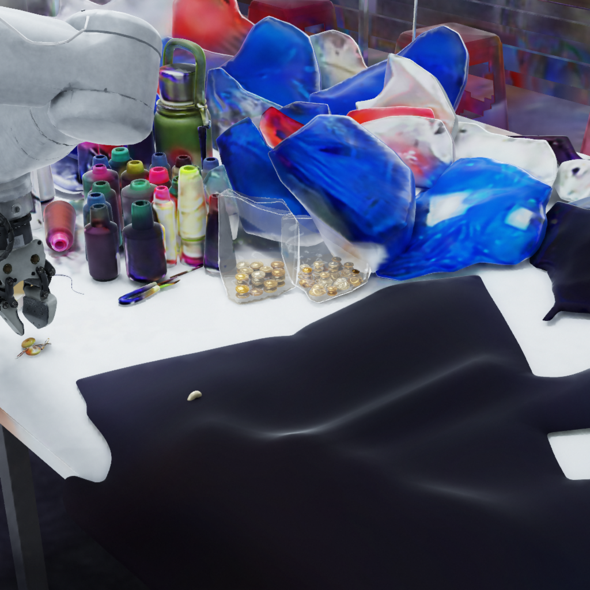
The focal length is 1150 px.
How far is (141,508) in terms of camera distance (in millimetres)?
1163

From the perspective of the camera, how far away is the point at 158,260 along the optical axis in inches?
63.88

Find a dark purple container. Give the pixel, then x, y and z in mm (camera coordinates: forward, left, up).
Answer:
[145, 253], at (1609, 210, 58)

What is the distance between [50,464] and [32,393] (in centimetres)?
12.8

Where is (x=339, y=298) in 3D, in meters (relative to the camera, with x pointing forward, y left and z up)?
(1.593, -0.062, -0.004)

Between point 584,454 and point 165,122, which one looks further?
point 165,122

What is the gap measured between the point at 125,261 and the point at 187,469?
51.0 cm

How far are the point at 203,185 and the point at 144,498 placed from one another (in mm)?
636

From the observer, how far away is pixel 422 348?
143.7cm

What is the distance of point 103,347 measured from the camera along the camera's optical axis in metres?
1.480

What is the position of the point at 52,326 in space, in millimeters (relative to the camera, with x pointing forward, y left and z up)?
(1530, 323, -43)

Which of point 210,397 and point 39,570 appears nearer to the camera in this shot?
point 210,397

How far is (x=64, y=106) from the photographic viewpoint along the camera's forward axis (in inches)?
42.57

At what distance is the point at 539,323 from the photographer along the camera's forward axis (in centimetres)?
151.9

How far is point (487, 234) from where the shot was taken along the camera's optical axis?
166.6cm

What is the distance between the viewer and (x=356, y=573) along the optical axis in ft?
3.507

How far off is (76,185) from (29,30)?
0.872m

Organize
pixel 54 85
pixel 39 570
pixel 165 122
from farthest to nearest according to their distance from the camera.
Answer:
pixel 39 570 → pixel 165 122 → pixel 54 85

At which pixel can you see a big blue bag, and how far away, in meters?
(331, 170), 1.565 meters
